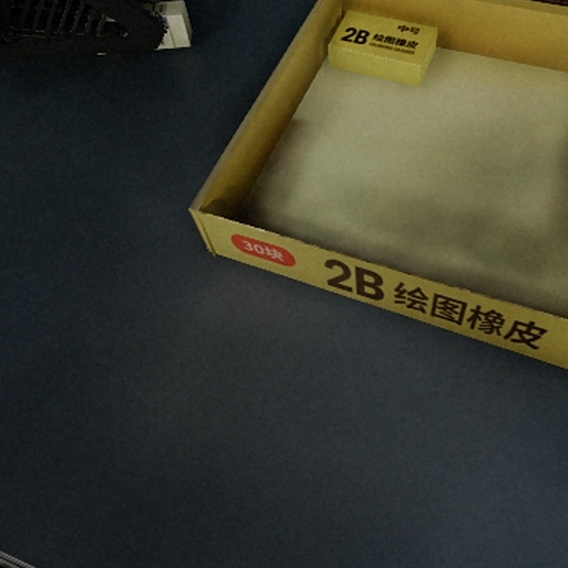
The width across the yellow eraser near x=384, y=49 works out to 2.6 centimeters.
The yellow eraser near x=384, y=49 is at a depth of 25.7 centimeters.
Comparing the yellow display box near x=535, y=151 and the white eraser near x=176, y=9, the more distant object is the white eraser.
